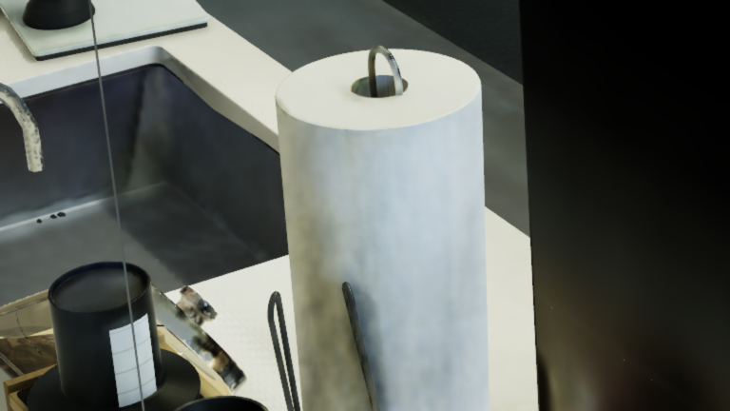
### What's the spatial distance between the paper towel holder at 271,322 and the spot at pixel 664,392 in centimetres? A rough figure will do.
About 94 centimetres.

### Which object, the spot at pixel 240,74 or the spot at pixel 390,206, has more distance to the camera?
The spot at pixel 240,74, it's more distant.

### I wonder if the spot at pixel 356,284 is further away from the camera than the spot at pixel 549,31. Return a boolean.
True

### What's the distance from my viewpoint to the paper towel holder at 271,322 in centimetres? A rough figure will do.
Roughly 171 centimetres from the viewpoint.

